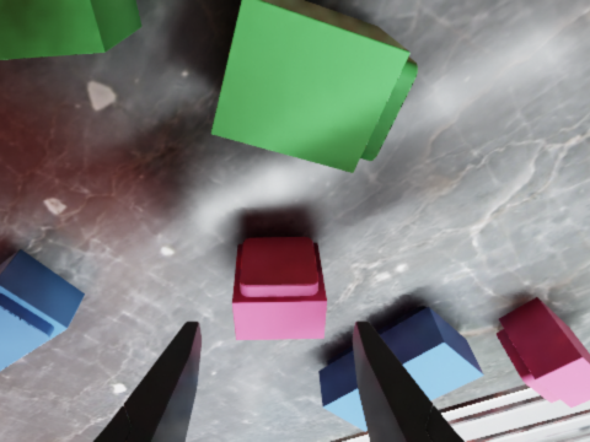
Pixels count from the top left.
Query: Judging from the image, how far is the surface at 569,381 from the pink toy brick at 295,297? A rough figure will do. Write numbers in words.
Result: Twelve centimetres.
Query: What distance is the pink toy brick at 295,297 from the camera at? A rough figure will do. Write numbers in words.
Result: Thirteen centimetres.
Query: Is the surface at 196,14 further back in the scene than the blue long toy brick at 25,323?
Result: No.
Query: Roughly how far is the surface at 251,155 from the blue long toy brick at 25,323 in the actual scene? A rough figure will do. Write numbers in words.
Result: Ten centimetres.
